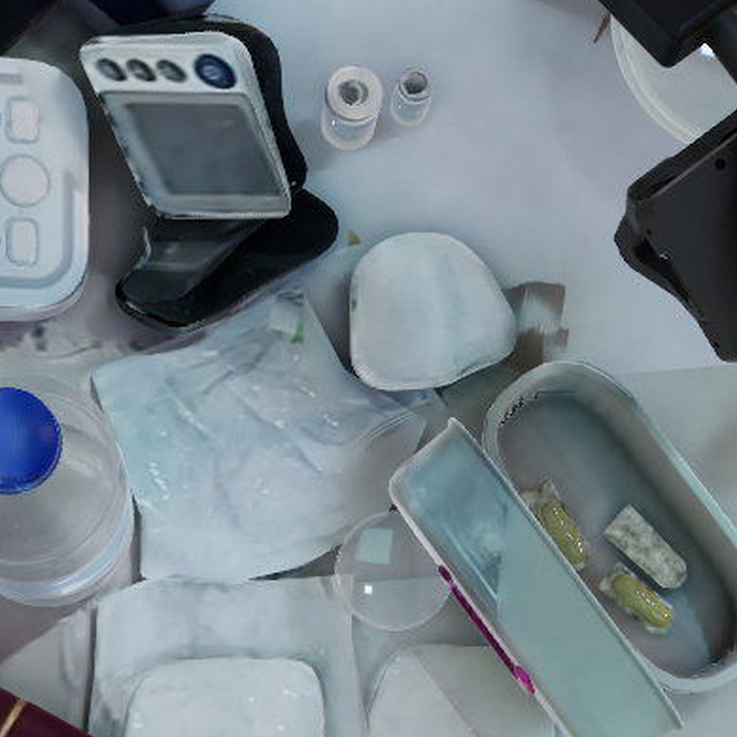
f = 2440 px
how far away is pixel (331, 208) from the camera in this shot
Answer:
39.8 inches
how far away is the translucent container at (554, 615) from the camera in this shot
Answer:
35.1 inches
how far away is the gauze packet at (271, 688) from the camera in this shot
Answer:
38.2 inches
